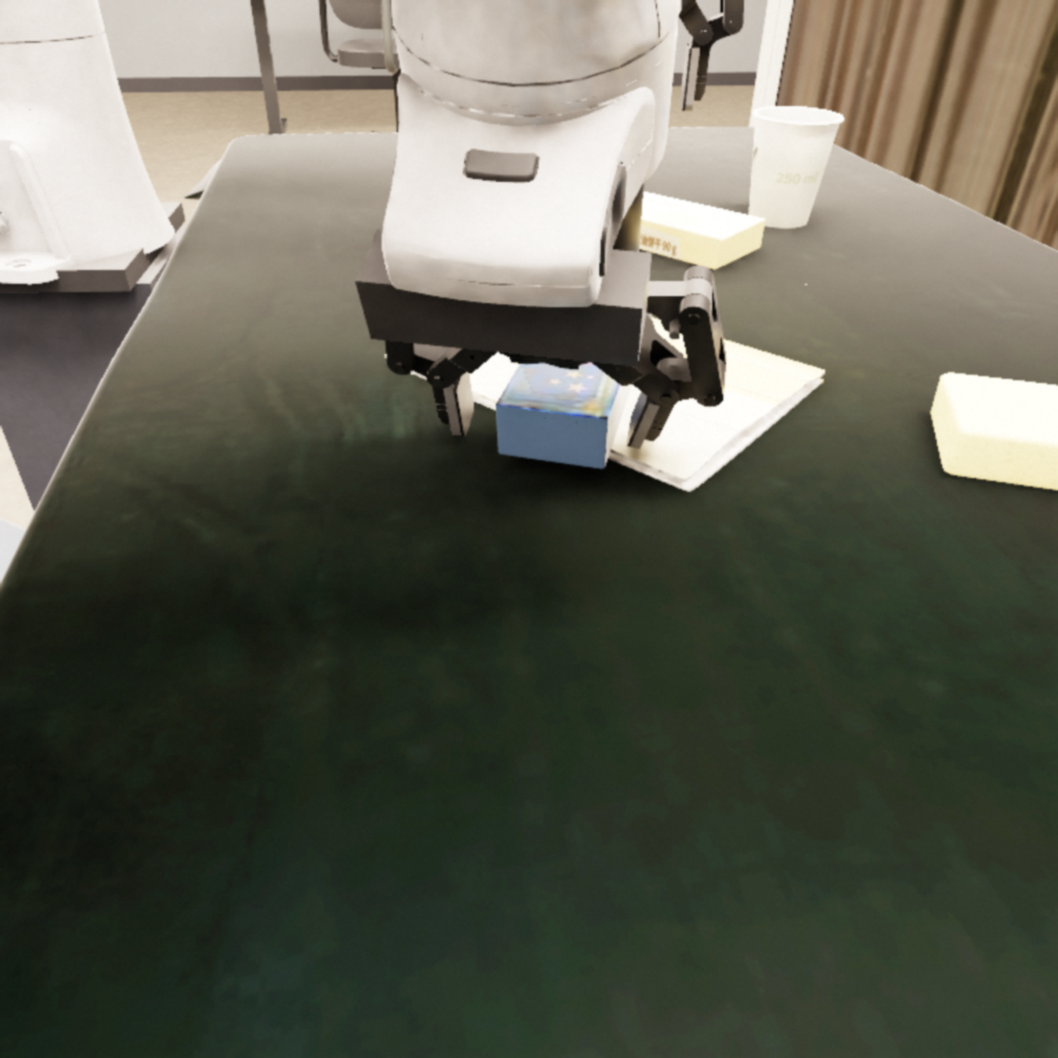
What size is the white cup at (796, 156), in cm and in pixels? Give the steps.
True size ≈ 10.6 cm
Opposite edges: (792, 227), (799, 106)
Apparent size = √((799 - 792)² + (227 - 106)²) = 121 px
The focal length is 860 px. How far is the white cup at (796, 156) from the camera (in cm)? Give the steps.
Distance = focal length · true size / apparent size = 860 · 10.6 / 121 = 75.3 cm
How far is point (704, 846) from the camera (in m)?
0.252
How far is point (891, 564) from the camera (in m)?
0.364
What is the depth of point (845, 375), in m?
0.512
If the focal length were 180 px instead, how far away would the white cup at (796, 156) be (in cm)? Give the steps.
Distance = focal length · true size / apparent size = 180 · 10.6 / 121 = 15.8 cm
